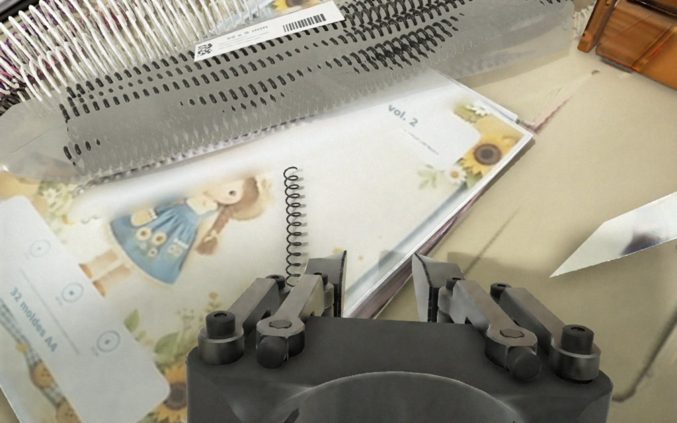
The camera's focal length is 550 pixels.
<question>camera to the point at [455, 402] distance pls
I need it in mm. Leave out the unit.</question>
<answer>87</answer>
<question>In the actual world, the white strip at [599, 246] is how far from the point at [166, 162] (mm)? Leave out the unit.</question>
<answer>240</answer>
<question>How far apart, point to point, are the black coil at [299, 233] and the point at [558, 384] (mm)? Leave out the unit.</question>
<answer>187</answer>
<question>The point at [424, 412] and the white strip at [599, 246]: which is further from the camera?</question>
<answer>white strip at [599, 246]</answer>
<question>Tell me the distance between the camera and the black coil at [299, 233]. I need it in mm. Leave out the unit.</question>
<answer>289</answer>
<question>How far apart are the point at [389, 168] and the point at [254, 209] in real space, point to point (mm)? Leave out the unit.</question>
<answer>80</answer>
